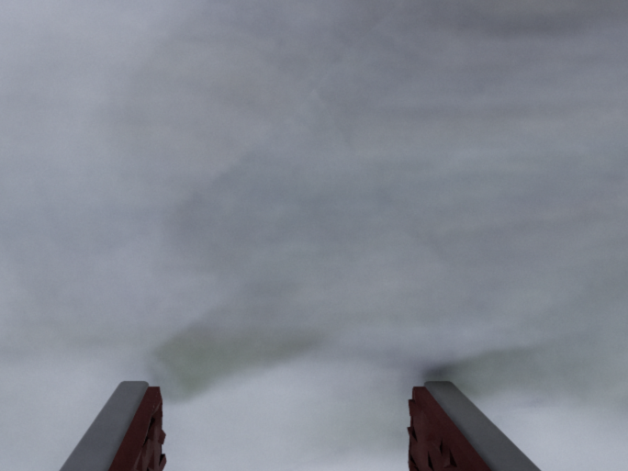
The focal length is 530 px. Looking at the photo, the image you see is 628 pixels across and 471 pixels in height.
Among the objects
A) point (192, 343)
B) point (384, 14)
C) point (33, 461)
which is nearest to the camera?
point (384, 14)

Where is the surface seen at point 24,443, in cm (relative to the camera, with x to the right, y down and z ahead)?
(-6.8, 4.9, 11.6)

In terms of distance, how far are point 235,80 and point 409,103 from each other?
2.2 cm

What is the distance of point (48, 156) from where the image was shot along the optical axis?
0.075 m

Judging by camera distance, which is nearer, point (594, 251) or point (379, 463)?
point (594, 251)

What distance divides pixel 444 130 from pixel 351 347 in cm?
4.4

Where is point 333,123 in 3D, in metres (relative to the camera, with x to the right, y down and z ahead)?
(0.002, -0.014, 0.069)

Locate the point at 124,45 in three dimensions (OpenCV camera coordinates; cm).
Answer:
(-2.6, -2.6, 6.9)

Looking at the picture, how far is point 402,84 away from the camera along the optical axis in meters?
0.067

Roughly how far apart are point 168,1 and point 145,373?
2.74 inches

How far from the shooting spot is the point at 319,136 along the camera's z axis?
0.070 metres

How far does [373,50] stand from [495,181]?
22mm

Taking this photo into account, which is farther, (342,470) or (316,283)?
(342,470)

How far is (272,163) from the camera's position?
71mm

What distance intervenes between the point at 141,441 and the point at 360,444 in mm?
66

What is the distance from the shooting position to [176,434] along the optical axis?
11.9cm

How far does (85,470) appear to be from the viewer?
64mm

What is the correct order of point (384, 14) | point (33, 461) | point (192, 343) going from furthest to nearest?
point (33, 461)
point (192, 343)
point (384, 14)

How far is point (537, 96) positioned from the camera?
0.063 meters

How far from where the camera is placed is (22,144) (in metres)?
0.075

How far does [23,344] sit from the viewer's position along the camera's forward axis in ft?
0.319

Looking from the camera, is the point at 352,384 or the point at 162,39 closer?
the point at 162,39
